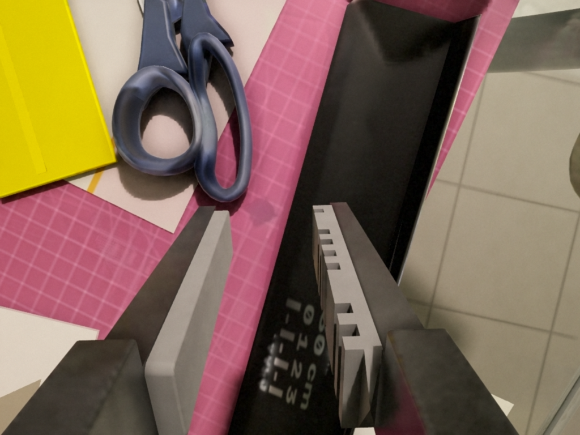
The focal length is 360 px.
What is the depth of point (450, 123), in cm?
17.6
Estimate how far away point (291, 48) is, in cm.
17.6
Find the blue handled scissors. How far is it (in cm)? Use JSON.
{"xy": [156, 63], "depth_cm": 16.5}
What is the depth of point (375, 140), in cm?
17.4
